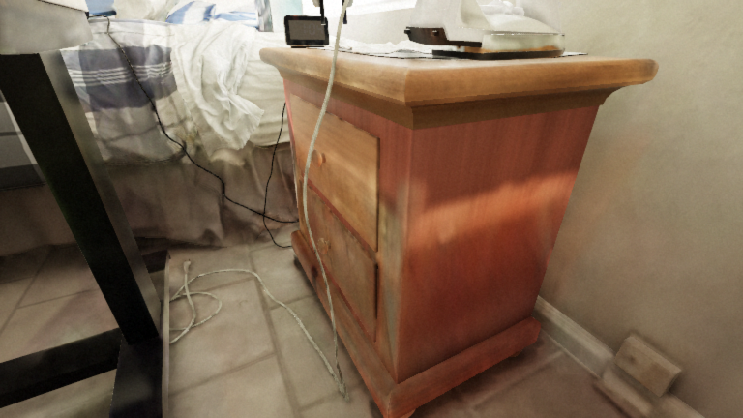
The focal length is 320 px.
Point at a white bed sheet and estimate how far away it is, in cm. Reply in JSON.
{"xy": [202, 79], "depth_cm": 88.4}
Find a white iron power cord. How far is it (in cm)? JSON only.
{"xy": [325, 104], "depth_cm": 42.5}
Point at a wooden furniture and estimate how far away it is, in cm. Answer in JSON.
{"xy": [345, 260], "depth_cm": 65.3}
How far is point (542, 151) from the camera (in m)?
0.480
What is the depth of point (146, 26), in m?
0.946
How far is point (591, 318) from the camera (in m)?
0.703
